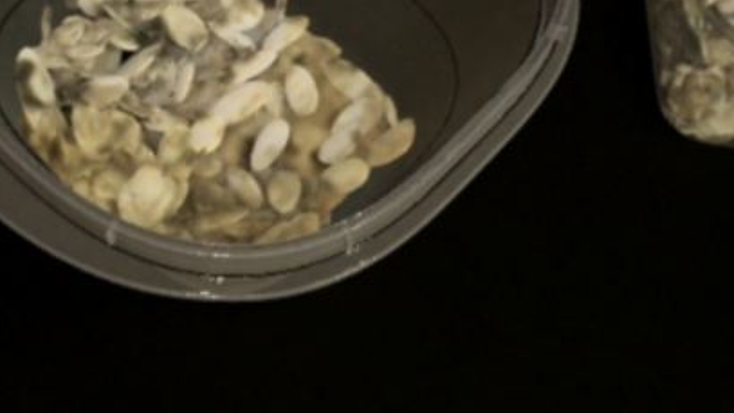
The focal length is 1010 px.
distance from camera to the spot at (505, 157)? Give it in inches.
13.1 inches.
Estimate the distance from the camera to the spot at (518, 303). Give it in inches.
12.1 inches.
How far away does the spot at (242, 374) sit from the point where this was shot? Give it in inches.
11.3 inches.
Compute the depth of the spot at (228, 148) in camera coordinates. Give it in inches.
12.2 inches.
